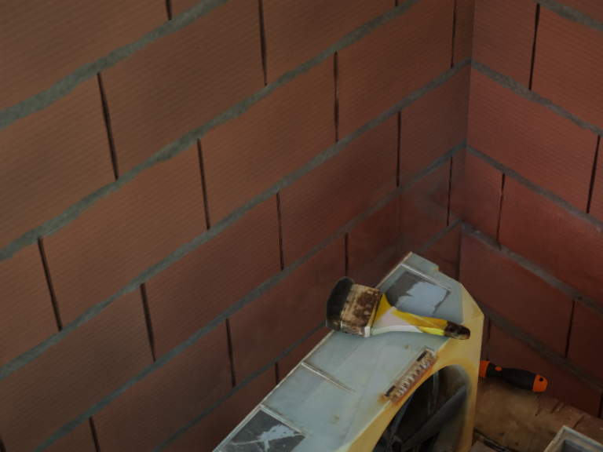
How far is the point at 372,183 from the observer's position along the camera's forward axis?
2.38 metres

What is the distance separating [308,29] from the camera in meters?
2.02

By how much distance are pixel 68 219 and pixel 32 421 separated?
0.36 m

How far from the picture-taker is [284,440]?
1.55 meters

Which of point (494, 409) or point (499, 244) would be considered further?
point (499, 244)

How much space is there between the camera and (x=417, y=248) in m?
2.63

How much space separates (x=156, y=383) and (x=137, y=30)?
0.69 meters

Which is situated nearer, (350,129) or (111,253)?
(111,253)

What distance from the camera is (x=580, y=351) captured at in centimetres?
264.7

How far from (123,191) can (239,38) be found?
0.28m

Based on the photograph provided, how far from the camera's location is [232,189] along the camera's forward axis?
2.08 meters

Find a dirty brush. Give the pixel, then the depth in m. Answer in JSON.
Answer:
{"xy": [366, 306], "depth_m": 1.676}

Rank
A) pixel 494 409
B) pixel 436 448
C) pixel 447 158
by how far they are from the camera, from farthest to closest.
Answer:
pixel 447 158 > pixel 494 409 > pixel 436 448

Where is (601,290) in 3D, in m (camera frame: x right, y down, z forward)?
(0.575, 0.124, 2.494)

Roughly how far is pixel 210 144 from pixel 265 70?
0.469 feet

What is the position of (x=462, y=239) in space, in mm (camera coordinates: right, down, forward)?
(338, 29, 2745)

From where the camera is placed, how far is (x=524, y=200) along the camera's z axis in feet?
8.28

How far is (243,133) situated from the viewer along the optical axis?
2.03m
